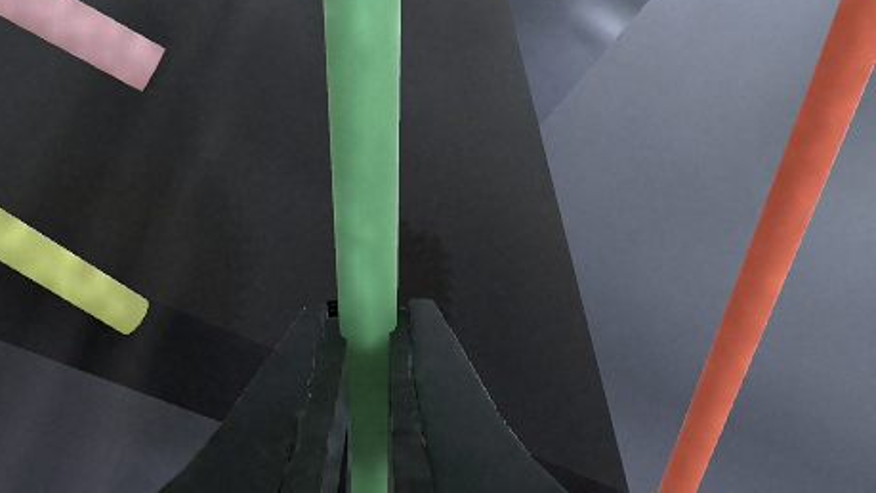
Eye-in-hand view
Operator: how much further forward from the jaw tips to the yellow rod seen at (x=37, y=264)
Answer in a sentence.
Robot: Moving straight along its axis, the tool tip reaches the level of the yellow rod seen at (x=37, y=264) after 19 millimeters.
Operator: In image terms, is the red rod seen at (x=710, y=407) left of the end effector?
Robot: Nope
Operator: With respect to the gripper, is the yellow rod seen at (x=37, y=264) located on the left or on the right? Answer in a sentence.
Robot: For alignment with the yellow rod seen at (x=37, y=264), the direction of travel is left.
